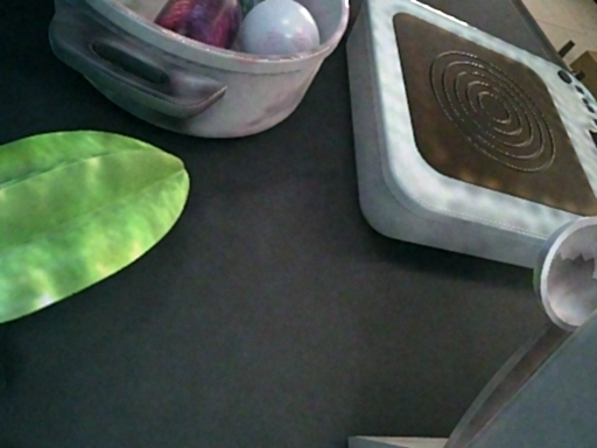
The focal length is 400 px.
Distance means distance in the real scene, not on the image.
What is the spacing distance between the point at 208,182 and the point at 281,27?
67 mm

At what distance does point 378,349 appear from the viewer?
0.16 metres

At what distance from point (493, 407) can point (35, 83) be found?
0.19m

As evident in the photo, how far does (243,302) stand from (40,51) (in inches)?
5.13

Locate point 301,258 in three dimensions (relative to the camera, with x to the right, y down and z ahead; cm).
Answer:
(0.1, 1.4, 16.3)

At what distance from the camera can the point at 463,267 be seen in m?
0.20

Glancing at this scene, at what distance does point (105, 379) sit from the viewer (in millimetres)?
117

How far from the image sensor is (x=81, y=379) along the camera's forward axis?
11.5 cm

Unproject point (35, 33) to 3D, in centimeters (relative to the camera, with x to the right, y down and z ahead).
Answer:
(-10.8, -7.9, 16.4)

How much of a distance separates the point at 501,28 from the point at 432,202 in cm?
29.1

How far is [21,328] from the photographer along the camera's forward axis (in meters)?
0.12

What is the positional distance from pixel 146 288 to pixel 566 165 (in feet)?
0.71

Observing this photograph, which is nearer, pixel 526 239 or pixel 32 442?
pixel 32 442

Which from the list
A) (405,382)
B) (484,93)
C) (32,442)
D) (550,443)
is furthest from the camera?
(484,93)

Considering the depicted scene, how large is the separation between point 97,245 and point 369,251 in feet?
0.37

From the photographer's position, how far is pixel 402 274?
0.18 metres

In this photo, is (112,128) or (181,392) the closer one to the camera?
(181,392)

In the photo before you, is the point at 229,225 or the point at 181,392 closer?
the point at 181,392

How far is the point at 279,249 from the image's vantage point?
0.16 metres

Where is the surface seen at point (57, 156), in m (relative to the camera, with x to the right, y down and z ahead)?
(-0.067, -0.019, 0.111)

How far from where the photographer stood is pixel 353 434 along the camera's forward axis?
0.14 meters

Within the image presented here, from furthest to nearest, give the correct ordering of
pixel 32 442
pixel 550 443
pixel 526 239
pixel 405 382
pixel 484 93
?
pixel 484 93, pixel 526 239, pixel 405 382, pixel 32 442, pixel 550 443

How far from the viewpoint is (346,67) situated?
0.780ft
